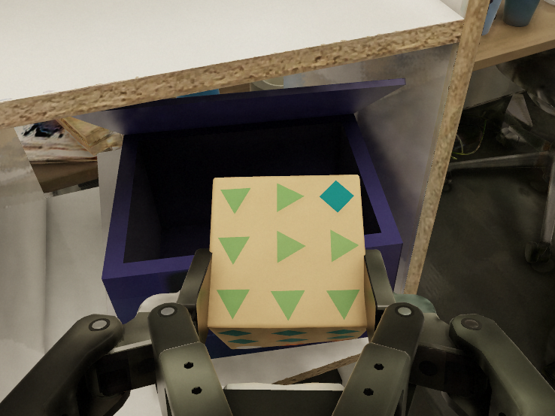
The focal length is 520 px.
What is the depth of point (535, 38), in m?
1.038
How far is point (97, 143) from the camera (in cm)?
74.2
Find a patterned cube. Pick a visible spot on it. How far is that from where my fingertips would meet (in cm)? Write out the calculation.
Where the fingertips would meet: at (289, 266), depth ≈ 20.5 cm
Patterned cube: at (315, 246), depth ≈ 19.1 cm
Ahead = object depth − fingertip depth = 19.1 − 20.5 = -1.4 cm
Right of the fingertips ≈ 1.0 cm
Down from the fingertips ≈ -1.0 cm
Distance = √(ahead² + right² + down²) = √((-1.4)² + 1.0² + (-1.0)²) = 2.0 cm
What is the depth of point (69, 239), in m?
0.547
